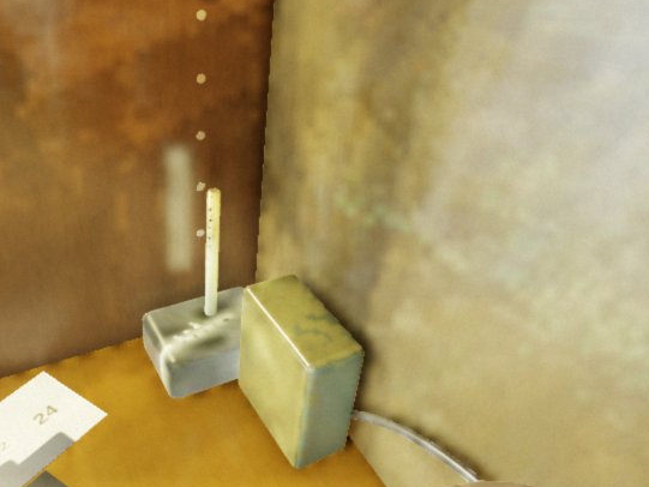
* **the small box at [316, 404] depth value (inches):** 12
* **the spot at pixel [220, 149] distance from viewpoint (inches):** 14
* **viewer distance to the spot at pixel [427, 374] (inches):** 11
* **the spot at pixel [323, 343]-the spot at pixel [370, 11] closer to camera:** spot at pixel [370, 11]
